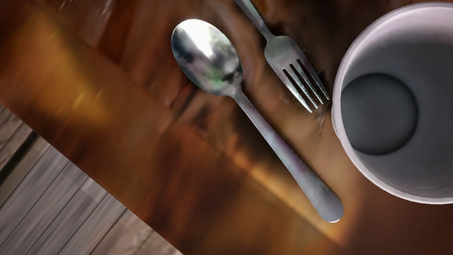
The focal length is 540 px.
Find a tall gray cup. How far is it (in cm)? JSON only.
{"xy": [440, 93], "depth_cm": 35.7}
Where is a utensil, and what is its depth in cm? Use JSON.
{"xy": [282, 52], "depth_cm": 43.3}
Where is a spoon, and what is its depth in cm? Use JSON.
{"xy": [213, 72], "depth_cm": 44.8}
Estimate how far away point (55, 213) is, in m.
1.229
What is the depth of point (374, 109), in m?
0.421
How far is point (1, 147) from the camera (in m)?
1.243
